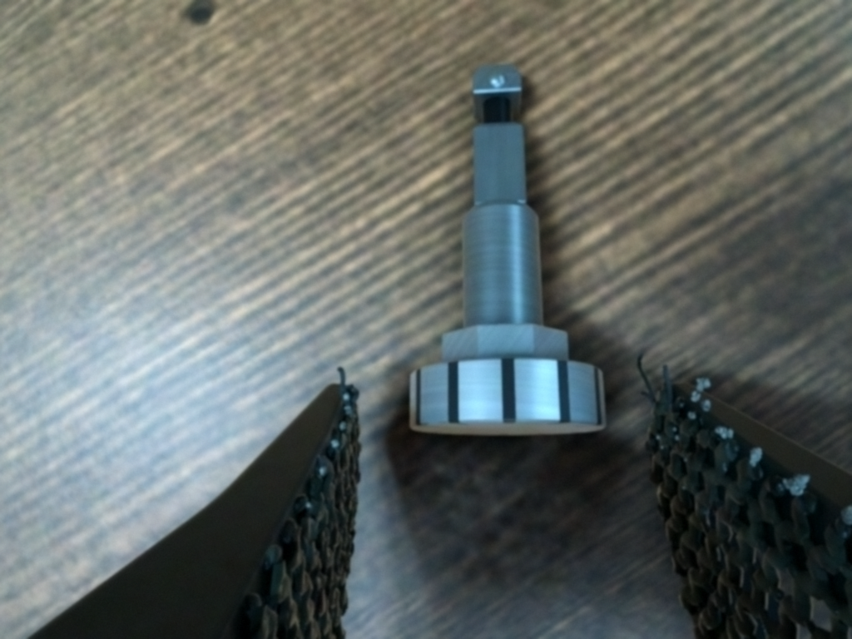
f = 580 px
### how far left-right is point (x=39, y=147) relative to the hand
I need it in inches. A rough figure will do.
Something like 3 inches left.

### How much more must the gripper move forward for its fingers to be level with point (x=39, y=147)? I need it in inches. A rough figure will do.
Roughly 2 inches.

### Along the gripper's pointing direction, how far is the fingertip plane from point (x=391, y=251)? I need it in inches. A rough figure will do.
Still 1 inch.

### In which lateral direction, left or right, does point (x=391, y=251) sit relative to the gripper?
left

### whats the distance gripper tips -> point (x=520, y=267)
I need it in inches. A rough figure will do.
approx 1 inch

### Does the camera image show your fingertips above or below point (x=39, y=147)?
The fingertips appear below point (x=39, y=147) in the camera image.

